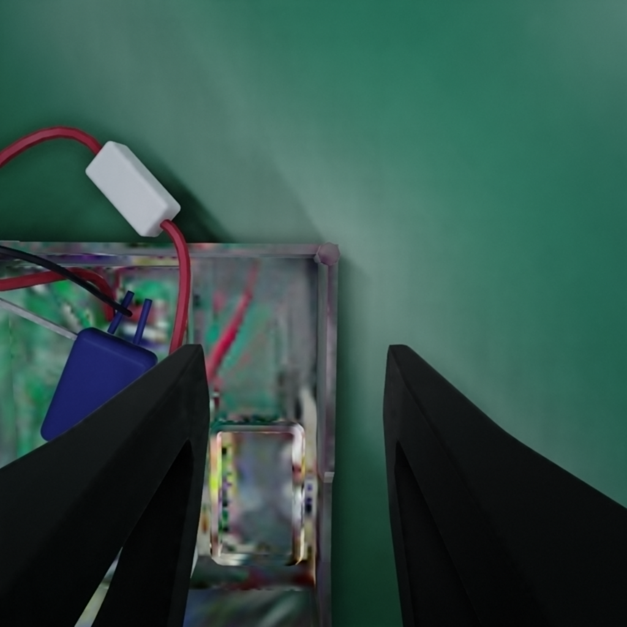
Of point (67, 366) and point (420, 555), the one sitting further away is point (67, 366).
Point (200, 432) and point (67, 366) are 54 millimetres apart.
Weighing point (312, 450) against point (200, 432) for camera distance, the nearer is point (200, 432).
Measured in 3D, the distance from point (122, 588) to point (420, 555) is 37 millimetres.
Along the camera's viewing axis, point (211, 600) is 154 millimetres out.
